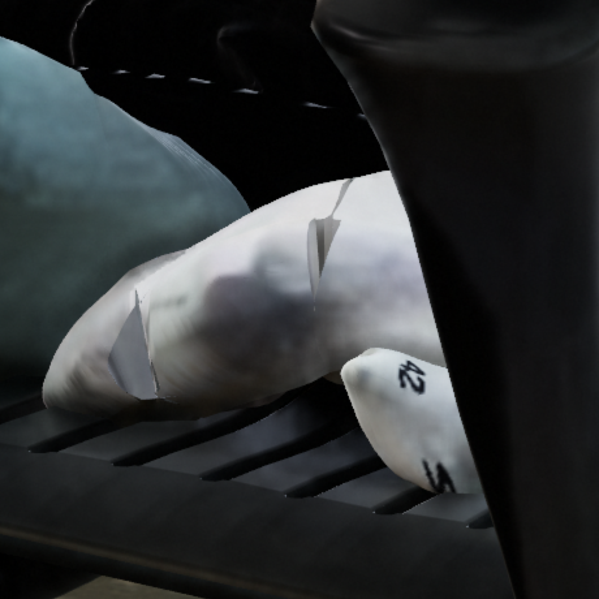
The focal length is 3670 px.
Question: Estimate depth: pixel (521, 451).
A. 165.7 centimeters
B. 80.3 centimeters
Answer: B.

Question: Who's farther from the camera here, pixel (115, 27) or pixel (357, 404)?
A. pixel (115, 27)
B. pixel (357, 404)
Answer: A.

Question: the depth at pixel (554, 435)?
A. 80.0 centimeters
B. 44.1 centimeters
Answer: A.

Question: Any idea how far pixel (357, 404) is from pixel (115, 27)?
A. 19.7 centimeters
B. 30.0 centimeters
C. 45.6 centimeters
Answer: A.

Question: Pixel (1, 4) is how far from the camera?
A. 65.8 centimeters
B. 112.7 centimeters
Answer: B.

Question: How far from the camera would you say pixel (369, 361) is?
A. 297.7 centimeters
B. 167.0 centimeters
C. 530.6 centimeters
D. 93.7 centimeters
Answer: D.

Question: how far is it pixel (369, 361) to pixel (554, 435)
A. 30.5 centimeters
B. 20.9 centimeters
C. 14.3 centimeters
Answer: C.

